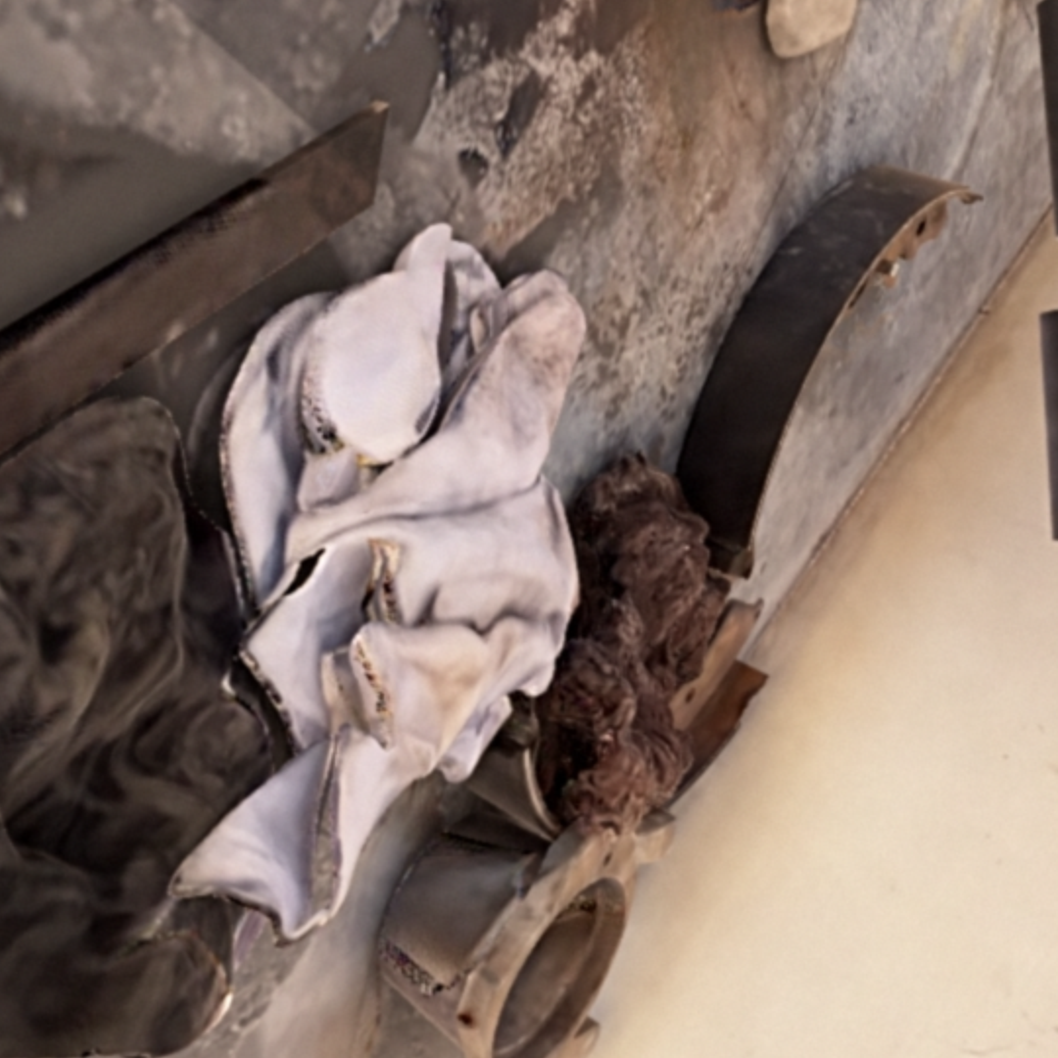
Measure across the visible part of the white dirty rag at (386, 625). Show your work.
Actual size ≈ 15.3 cm
Opposite edges: (361, 847), (432, 225)
Size in the image = √((432 - 361)² + (847 - 225)²) = 626 px
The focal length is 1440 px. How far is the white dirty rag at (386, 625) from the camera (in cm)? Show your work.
Distance = focal length × actual size / size in the image = 1440 × 15.3 / 626 = 35.2 cm
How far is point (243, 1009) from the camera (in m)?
0.439
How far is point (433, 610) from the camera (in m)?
0.354
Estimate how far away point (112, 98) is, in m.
0.281
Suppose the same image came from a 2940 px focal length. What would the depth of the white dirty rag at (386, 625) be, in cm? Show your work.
Distance = focal length × actual size / size in the image = 2940 × 15.3 / 626 = 71.9 cm
